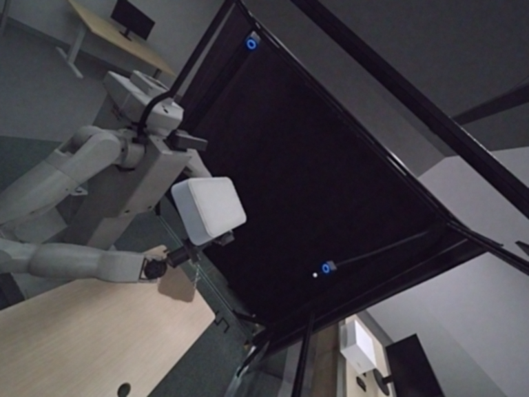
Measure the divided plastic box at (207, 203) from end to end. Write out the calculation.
Actual size ≈ 22.2 cm
Edge pixels: (197, 177), (220, 234)
Size in the image = √((220 − 197)² + (234 − 177)²) = 61 px
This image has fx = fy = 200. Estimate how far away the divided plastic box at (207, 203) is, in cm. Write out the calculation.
Distance from the camera = focal length × actual size ÷ size in the image = 200 × 22.2 ÷ 61 = 72.8 cm
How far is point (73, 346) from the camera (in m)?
0.803
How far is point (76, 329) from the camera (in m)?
0.839
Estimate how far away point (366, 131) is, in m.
1.567
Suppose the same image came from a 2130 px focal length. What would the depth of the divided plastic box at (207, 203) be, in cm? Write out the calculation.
Distance from the camera = focal length × actual size ÷ size in the image = 2130 × 22.2 ÷ 61 = 775.2 cm
